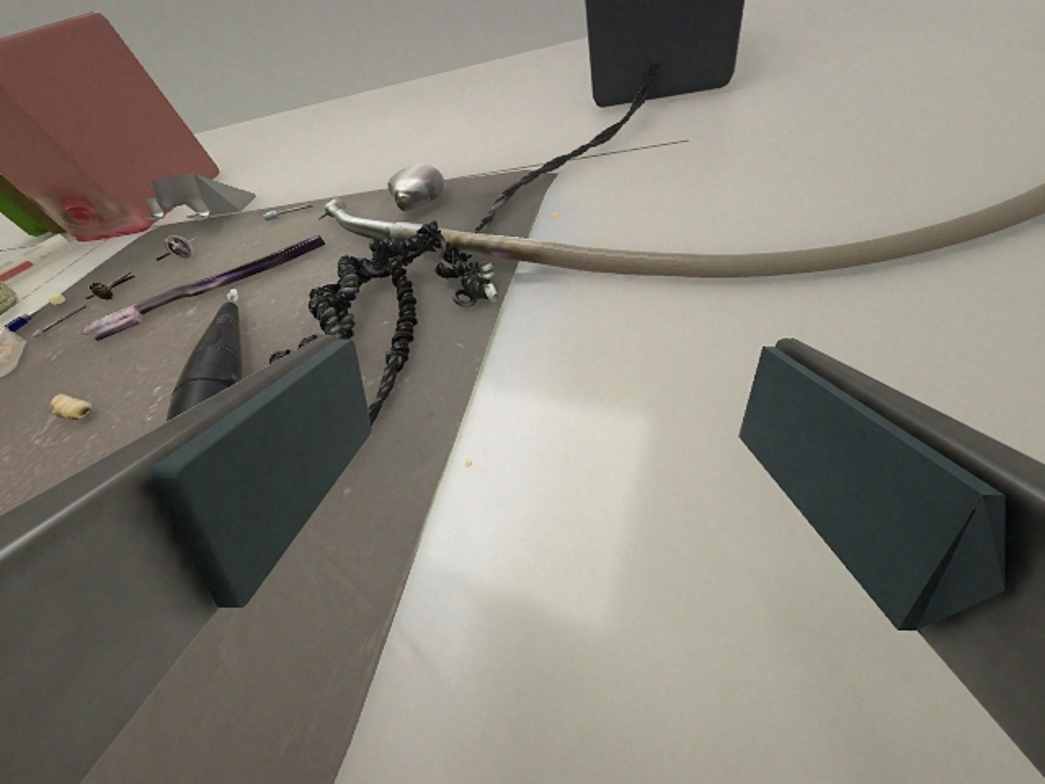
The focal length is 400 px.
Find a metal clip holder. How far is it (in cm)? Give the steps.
Position in the image: (204, 190)
Endpoints: (198, 175), (198, 220)
Size in the image = 220 - 175 = 45 px
True size ≈ 4.5 cm
Depth = focal length * true size / size in the image = 400 * 4.5 / 45 = 40.0 cm
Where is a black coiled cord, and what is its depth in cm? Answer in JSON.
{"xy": [469, 275], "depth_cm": 22.8}
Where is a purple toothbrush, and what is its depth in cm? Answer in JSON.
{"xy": [206, 285], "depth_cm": 32.0}
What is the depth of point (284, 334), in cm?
26.2
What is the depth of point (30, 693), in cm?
3.1
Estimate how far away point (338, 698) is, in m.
0.124
